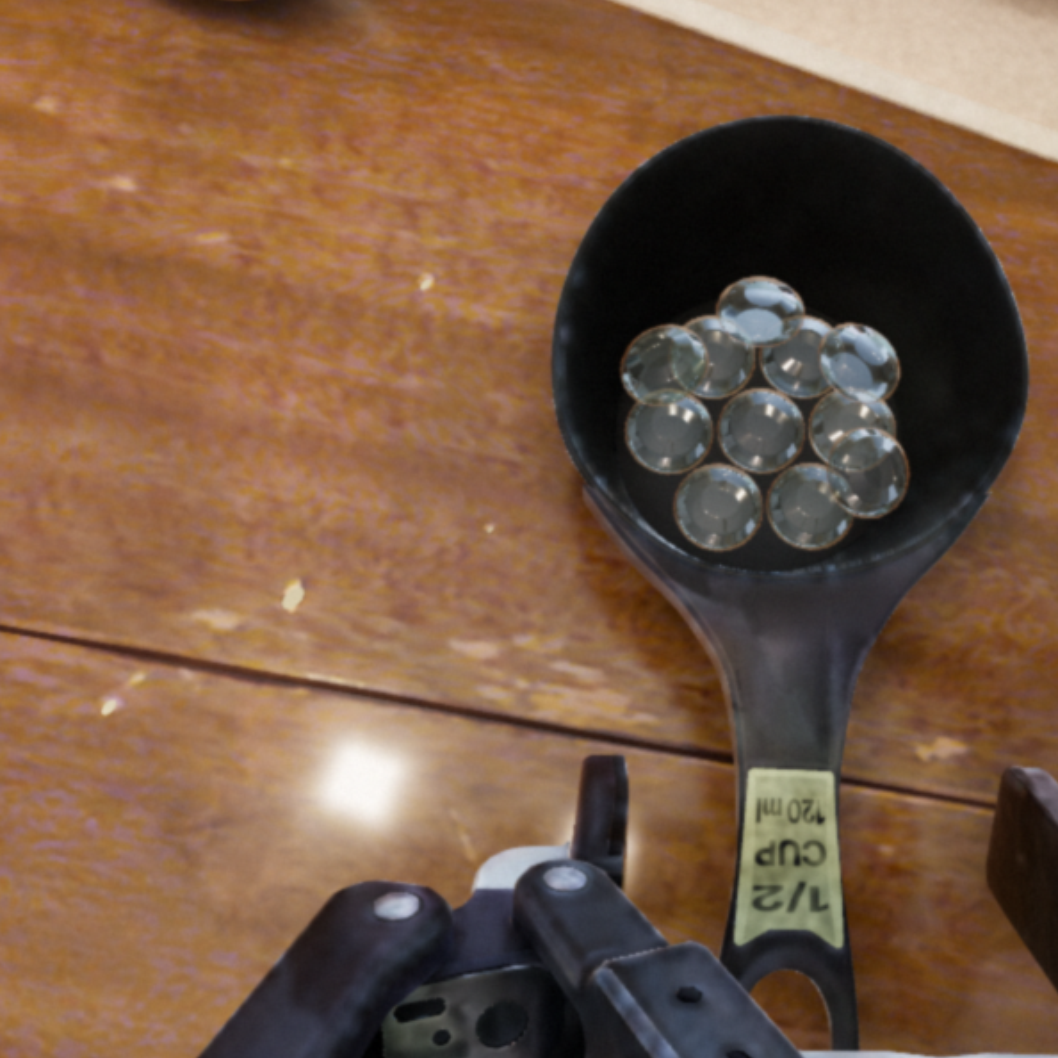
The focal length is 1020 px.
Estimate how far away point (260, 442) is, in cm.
20.6
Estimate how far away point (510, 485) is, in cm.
20.6
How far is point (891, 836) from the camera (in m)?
0.196
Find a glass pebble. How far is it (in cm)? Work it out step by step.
Pixel: (674, 430)
Edges: (627, 440), (712, 431)
Size in the image = √((712 − 627)² + (440 − 431)²) = 85 px
True size ≈ 1.7 cm
Distance from the camera = focal length × true size ÷ size in the image = 1020 × 1.7 ÷ 85 = 20.4 cm
